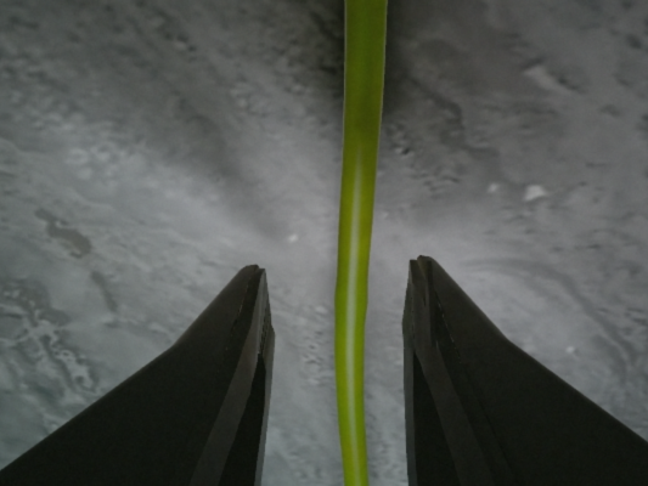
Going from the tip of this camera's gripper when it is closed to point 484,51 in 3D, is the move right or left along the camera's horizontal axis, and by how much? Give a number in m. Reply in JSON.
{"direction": "right", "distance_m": 0.023}

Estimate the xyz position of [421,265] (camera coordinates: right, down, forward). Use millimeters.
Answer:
(15, 4, 101)

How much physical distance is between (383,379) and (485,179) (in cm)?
5.4

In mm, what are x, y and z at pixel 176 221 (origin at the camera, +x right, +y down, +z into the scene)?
(-28, -4, 121)

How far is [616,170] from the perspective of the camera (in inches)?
4.45

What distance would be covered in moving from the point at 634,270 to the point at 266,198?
7.3 cm

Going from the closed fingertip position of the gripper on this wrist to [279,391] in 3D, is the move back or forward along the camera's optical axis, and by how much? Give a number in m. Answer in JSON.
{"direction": "forward", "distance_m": 0.037}

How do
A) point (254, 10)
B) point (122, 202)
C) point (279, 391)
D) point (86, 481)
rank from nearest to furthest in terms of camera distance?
point (86, 481), point (254, 10), point (122, 202), point (279, 391)

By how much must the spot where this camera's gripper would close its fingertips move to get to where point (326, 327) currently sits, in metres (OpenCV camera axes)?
(-0.002, 0.010, 0.025)

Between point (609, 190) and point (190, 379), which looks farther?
point (609, 190)

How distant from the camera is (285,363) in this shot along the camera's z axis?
14.2 centimetres

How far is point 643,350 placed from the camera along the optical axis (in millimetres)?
138

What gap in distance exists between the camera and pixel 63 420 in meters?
0.15

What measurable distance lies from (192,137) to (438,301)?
0.05 meters

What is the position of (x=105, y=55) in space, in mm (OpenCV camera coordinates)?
(-35, -30, 103)

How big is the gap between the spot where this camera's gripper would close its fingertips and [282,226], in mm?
19

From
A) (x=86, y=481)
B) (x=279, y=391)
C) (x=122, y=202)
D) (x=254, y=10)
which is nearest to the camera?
(x=86, y=481)

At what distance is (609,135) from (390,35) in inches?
1.65

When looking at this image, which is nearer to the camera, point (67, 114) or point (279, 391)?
point (67, 114)

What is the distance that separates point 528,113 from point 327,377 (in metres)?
0.07

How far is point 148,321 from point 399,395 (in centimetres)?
5.8

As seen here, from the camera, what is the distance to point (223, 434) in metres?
0.07

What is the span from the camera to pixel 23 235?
0.406 ft

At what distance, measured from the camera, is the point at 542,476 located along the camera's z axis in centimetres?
5.0

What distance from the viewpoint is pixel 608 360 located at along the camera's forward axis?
140 millimetres

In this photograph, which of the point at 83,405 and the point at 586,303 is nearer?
the point at 586,303

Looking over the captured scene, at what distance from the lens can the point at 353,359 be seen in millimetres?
130
